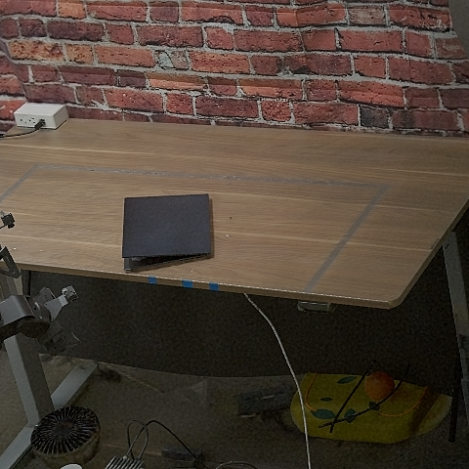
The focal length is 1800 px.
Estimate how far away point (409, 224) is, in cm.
422.9
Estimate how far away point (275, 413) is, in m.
5.19
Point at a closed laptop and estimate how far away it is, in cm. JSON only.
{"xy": [154, 227], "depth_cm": 441.0}
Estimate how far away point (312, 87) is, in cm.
472.6
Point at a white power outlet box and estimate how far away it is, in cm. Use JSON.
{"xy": [37, 111], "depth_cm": 512.7}
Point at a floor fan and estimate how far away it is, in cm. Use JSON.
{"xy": [67, 447], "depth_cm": 517.5}
